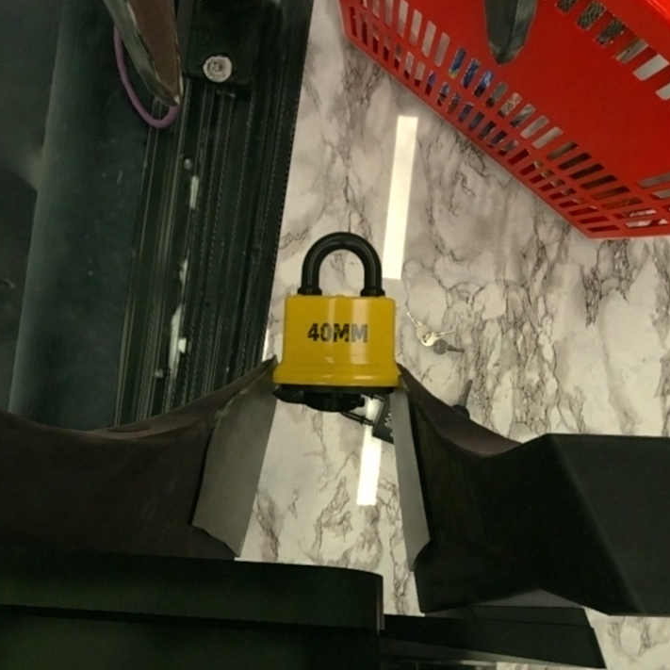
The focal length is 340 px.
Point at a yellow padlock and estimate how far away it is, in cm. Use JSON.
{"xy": [317, 329], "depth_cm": 12.7}
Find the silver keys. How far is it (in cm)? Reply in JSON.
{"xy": [426, 332], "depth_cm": 39.4}
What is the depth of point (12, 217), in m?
0.379
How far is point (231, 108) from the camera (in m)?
0.386
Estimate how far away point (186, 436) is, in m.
0.073
